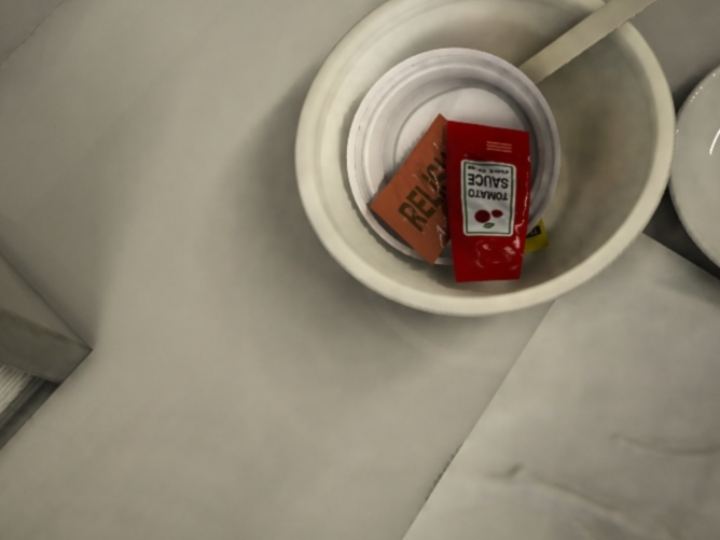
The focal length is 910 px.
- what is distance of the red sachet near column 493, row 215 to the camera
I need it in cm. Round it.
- About 38 centimeters
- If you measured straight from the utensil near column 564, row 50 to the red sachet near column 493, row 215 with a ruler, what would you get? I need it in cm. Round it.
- About 8 centimeters
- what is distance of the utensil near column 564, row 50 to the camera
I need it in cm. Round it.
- About 38 centimeters
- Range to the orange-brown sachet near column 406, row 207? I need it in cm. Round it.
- About 39 centimeters
